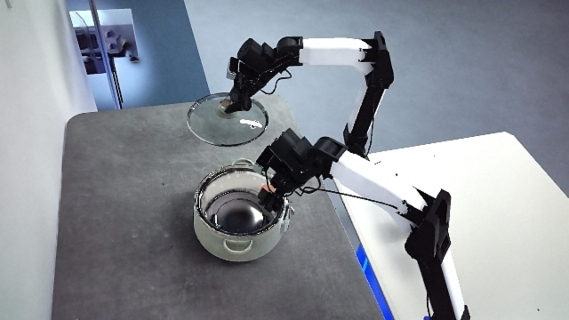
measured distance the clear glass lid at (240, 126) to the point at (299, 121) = 150 cm.
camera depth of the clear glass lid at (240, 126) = 119 cm.
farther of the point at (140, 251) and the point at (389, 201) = The point at (140, 251).
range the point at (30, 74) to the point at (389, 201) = 97 cm.
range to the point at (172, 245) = 114 cm.
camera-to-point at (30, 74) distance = 111 cm.
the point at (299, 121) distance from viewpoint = 268 cm.
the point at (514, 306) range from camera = 110 cm.
